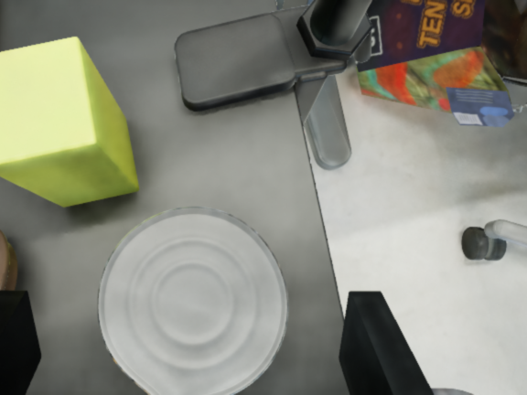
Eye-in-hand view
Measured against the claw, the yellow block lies left.
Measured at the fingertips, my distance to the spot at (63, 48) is 7.1 centimetres.
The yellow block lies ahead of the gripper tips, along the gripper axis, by 1.8 centimetres.
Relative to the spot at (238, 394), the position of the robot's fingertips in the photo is higher.
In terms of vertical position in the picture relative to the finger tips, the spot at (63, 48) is further up.
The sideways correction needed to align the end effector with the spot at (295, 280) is 3.4 centimetres right.
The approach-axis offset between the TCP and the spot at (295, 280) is 4.1 centimetres.
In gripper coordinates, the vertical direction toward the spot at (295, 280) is down.
